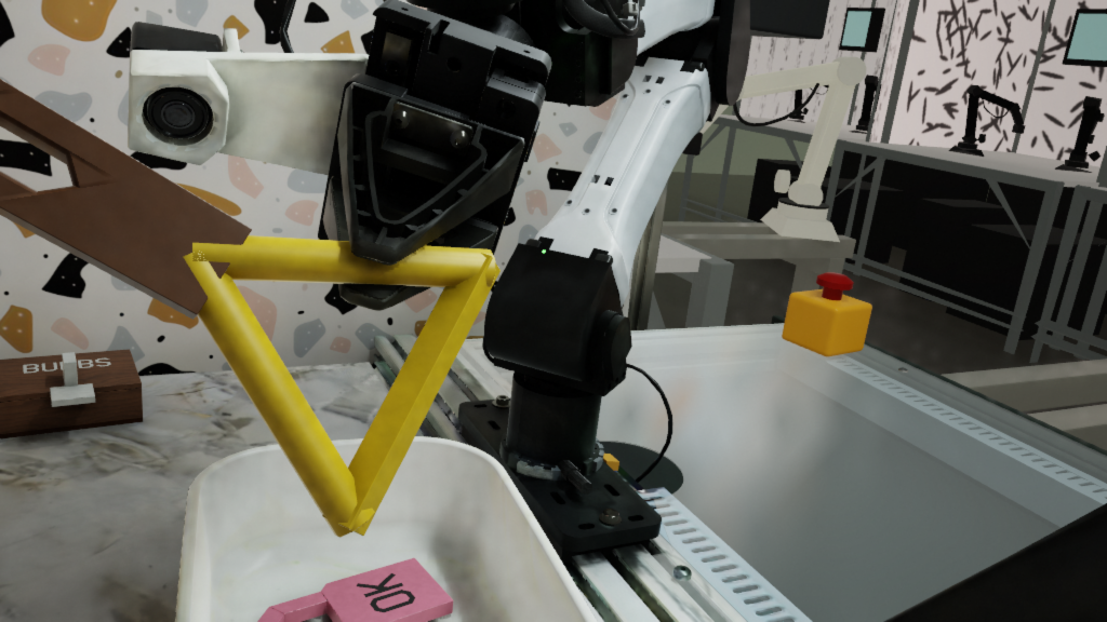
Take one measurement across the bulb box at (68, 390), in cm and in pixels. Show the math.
Real size ≈ 5.5 cm
Endpoints: (65, 353), (72, 430)
Size in pixels = √((72 − 65)² + (430 − 353)²) = 77 px
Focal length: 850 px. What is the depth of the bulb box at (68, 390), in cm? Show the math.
Distance from the camera = focal length × real size ÷ size in pixels = 850 × 5.5 ÷ 77 = 60.7 cm
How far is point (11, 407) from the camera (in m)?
0.577
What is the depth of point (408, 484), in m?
0.502
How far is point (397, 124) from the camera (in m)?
0.289
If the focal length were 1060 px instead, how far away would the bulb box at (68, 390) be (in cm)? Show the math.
Distance from the camera = focal length × real size ÷ size in pixels = 1060 × 5.5 ÷ 77 = 75.7 cm
